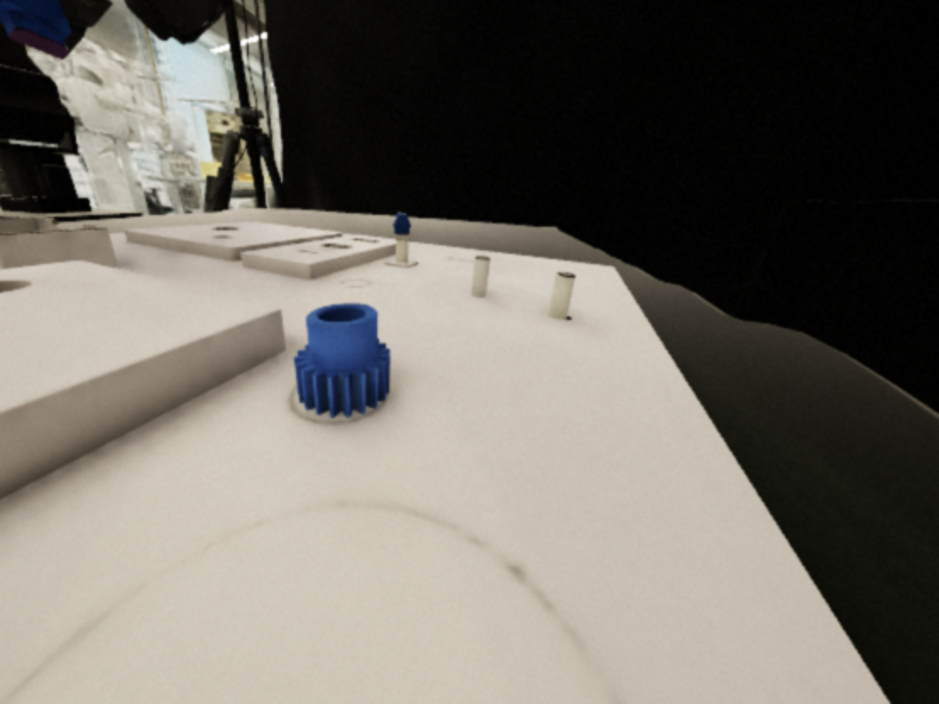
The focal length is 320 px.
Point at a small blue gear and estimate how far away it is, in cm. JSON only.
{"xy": [329, 361], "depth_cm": 6.9}
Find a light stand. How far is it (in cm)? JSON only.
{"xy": [247, 129], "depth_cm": 71.8}
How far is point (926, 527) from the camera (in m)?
0.060
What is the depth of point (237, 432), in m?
0.065
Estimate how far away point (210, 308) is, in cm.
8.9
